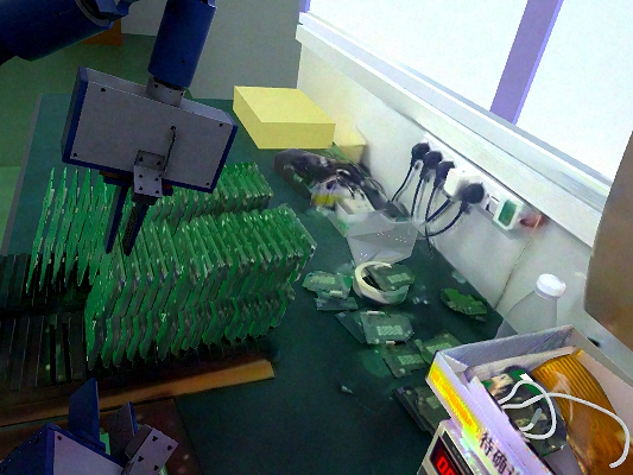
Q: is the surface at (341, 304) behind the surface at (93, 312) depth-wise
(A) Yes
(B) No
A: (A)
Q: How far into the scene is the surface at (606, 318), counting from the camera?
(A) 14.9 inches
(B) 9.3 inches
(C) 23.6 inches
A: (C)
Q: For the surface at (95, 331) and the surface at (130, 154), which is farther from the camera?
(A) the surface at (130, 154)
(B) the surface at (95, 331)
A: (B)
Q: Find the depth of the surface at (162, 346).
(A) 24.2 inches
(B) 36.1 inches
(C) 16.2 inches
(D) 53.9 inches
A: (A)
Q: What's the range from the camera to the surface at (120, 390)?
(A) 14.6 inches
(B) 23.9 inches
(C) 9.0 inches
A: (B)
